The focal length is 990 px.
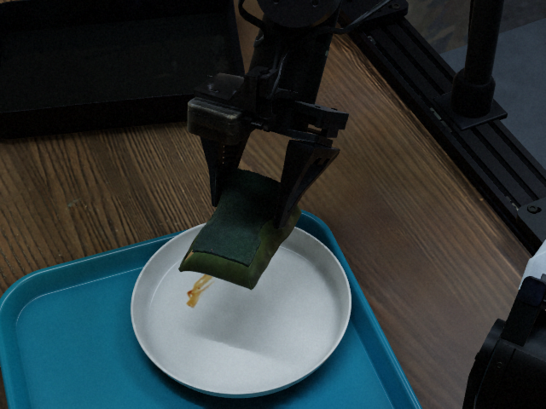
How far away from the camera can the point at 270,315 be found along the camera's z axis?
0.836 meters

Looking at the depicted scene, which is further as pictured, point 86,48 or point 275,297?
point 86,48

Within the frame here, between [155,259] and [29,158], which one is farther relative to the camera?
[29,158]

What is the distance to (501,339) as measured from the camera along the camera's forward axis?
0.461m

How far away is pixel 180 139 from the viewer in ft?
3.265

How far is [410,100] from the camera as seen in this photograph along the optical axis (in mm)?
1008

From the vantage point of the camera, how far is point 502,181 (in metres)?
0.919

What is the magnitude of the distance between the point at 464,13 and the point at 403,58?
1184mm

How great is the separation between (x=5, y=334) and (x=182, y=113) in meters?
0.298

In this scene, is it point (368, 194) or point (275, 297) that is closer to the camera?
point (275, 297)

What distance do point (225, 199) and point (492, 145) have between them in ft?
0.996

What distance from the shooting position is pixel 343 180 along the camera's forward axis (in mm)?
951

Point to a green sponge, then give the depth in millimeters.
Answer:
(234, 244), 750 millimeters

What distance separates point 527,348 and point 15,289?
51.7 cm

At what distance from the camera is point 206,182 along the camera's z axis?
37.53 inches

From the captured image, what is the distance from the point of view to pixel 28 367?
81.1 centimetres

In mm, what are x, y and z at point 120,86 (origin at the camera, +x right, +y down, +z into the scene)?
(-160, -124, 1040)

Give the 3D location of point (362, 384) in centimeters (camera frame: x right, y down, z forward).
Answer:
(7.1, 14.4, 79.2)
